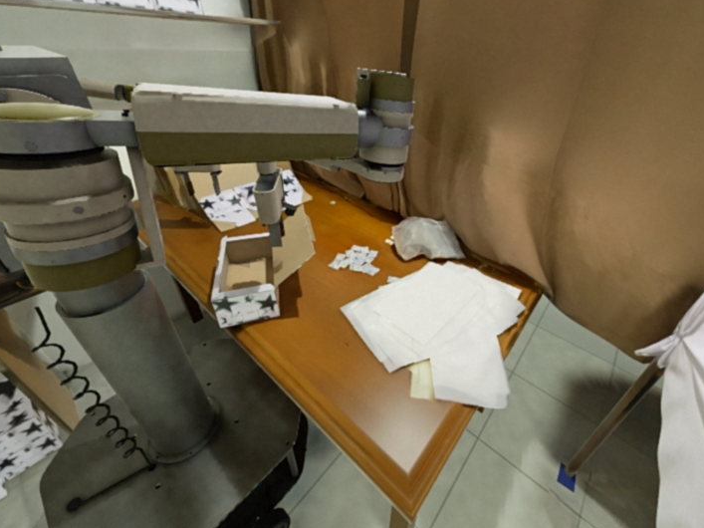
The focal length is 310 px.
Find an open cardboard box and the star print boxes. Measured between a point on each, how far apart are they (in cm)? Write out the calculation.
Open cardboard box: pixel (252, 294), depth ≈ 79.0 cm
Star print boxes: pixel (9, 464), depth ≈ 110.9 cm
Gap across the image ≈ 120.6 cm
Depth gap = 110.9 - 79.0 = 31.9 cm
Distance = √(gap across the image² + depth gap²) = √(120.6² + 31.9²) = 124.7 cm
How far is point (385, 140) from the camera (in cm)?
41.2
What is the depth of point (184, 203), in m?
1.313
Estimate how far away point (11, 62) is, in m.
0.380
